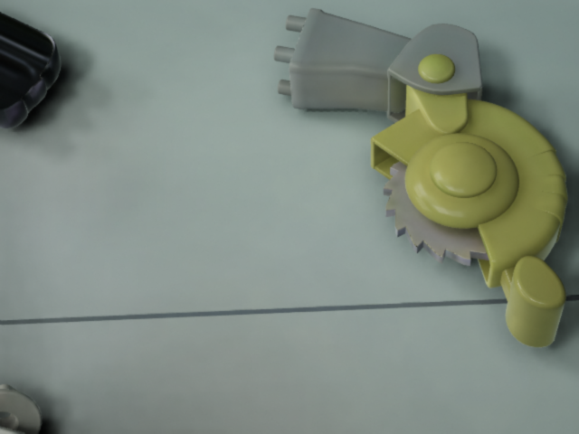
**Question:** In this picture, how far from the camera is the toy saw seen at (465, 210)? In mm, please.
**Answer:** 482

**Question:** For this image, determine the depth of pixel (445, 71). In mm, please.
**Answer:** 517

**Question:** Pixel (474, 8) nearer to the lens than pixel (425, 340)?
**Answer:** no

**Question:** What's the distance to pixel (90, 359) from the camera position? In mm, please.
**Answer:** 501

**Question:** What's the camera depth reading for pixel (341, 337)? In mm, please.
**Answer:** 501

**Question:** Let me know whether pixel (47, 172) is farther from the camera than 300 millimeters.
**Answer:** yes

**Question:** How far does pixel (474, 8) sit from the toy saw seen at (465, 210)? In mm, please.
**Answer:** 151

